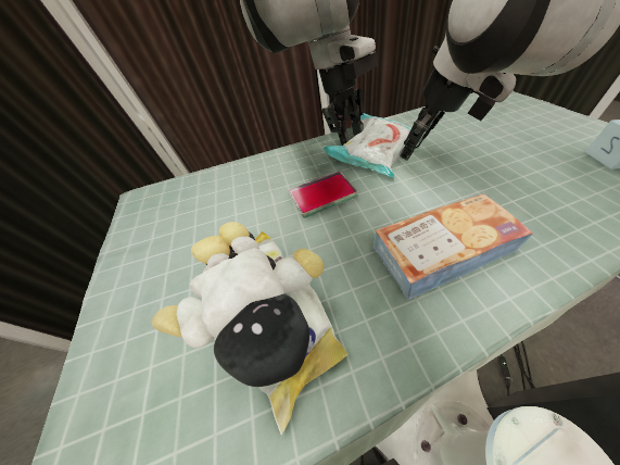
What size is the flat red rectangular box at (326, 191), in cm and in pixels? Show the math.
Actual size ~ 12.1 cm
Opposite edges: (295, 204), (349, 182)
Size in pixels = sqrt((349 - 295)**2 + (204 - 182)**2) = 58 px
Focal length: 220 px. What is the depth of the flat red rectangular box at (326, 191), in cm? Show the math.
Depth = focal length * actual size / size in pixels = 220 * 12.1 / 58 = 45.9 cm
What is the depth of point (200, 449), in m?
0.225
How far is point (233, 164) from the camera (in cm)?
56.5
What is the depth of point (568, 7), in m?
0.196
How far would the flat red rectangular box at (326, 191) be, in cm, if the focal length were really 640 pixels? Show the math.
Depth = focal length * actual size / size in pixels = 640 * 12.1 / 58 = 133.5 cm
